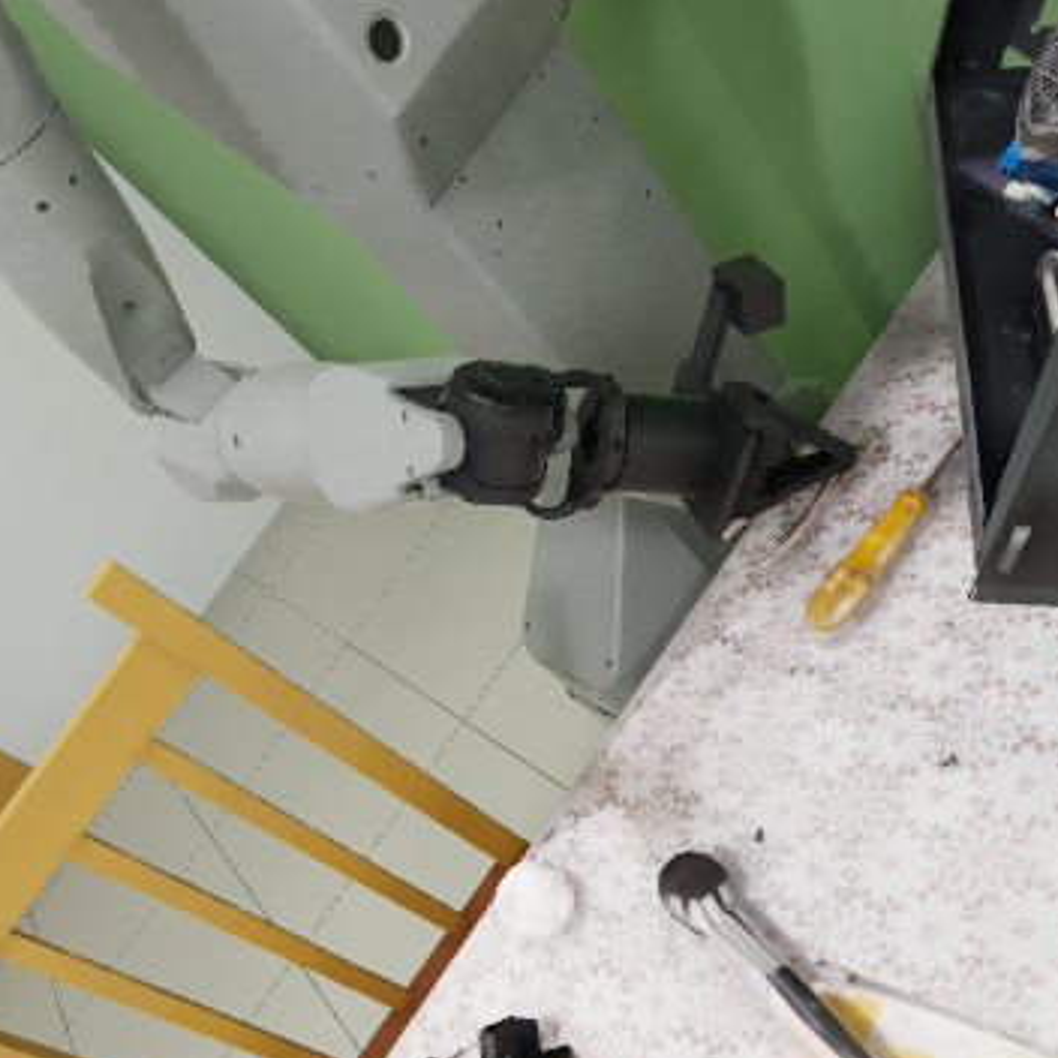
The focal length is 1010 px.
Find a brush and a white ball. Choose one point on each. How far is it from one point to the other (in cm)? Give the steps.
Brush: at (686, 885), depth: about 51.0 cm
White ball: at (518, 900), depth: about 57.3 cm
Offset in the image plane: about 8.4 cm
Depth offset = 57.3 - 51.0 = 6.3 cm
Distance = sqrt(offset in the image plane^2 + depth offset^2) = sqrt(8.4^2 + 6.3^2) = 10.5 cm
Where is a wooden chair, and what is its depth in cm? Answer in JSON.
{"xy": [40, 822], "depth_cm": 82.9}
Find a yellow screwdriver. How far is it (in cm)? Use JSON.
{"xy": [894, 527], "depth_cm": 55.8}
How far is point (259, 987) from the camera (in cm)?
197.6
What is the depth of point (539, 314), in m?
0.830
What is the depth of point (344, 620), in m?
2.514
